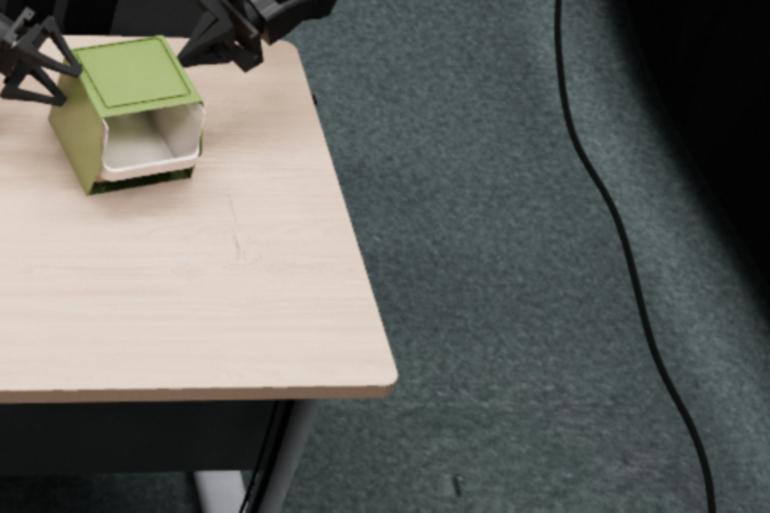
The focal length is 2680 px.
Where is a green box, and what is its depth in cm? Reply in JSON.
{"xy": [131, 88], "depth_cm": 330.7}
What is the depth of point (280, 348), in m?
3.222
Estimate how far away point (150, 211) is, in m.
3.340
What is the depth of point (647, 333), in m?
4.235
